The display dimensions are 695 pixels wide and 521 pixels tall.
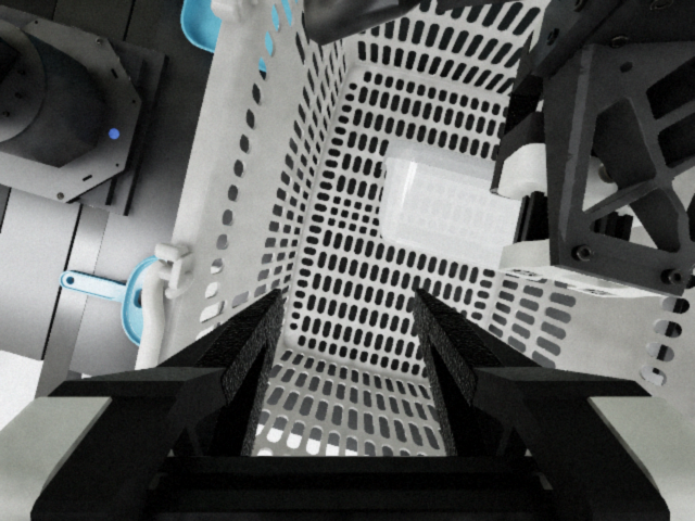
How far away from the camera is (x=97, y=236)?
1.352 feet

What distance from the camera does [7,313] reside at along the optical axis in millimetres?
417

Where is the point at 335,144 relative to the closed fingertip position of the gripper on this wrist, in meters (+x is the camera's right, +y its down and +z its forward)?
(-0.016, -0.170, 0.266)

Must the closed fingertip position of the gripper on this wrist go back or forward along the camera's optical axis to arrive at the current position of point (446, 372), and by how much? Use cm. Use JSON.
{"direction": "back", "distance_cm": 2.6}

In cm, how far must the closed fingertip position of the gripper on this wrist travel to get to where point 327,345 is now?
28.8

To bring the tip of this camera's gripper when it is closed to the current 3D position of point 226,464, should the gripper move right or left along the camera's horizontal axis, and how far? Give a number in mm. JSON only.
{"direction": "left", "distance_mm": 24}

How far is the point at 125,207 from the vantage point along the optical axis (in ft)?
1.32

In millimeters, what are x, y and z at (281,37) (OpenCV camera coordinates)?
(-45, -151, 216)

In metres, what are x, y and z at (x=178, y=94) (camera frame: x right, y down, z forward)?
(-0.214, -0.210, 0.404)

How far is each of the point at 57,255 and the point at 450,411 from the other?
517 mm

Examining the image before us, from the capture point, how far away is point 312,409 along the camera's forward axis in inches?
11.91

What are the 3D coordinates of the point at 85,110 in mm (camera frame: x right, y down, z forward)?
(-295, -169, 358)

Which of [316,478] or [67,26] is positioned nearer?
[316,478]

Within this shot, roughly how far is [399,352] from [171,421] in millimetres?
380

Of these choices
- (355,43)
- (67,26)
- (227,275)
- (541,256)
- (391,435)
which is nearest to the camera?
(541,256)

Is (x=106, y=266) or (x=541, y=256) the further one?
(x=106, y=266)

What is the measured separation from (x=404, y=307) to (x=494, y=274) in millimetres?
124

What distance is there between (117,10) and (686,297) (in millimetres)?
640

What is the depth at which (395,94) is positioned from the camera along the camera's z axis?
0.40 metres

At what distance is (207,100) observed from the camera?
0.17 meters

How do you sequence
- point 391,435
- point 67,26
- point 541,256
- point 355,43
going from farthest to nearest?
1. point 67,26
2. point 355,43
3. point 391,435
4. point 541,256

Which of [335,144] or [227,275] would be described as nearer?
[227,275]

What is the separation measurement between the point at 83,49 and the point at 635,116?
1.761 feet

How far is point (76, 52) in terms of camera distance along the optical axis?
1.251 ft

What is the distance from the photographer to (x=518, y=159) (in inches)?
5.04

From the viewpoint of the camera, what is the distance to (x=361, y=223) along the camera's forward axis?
0.41 m
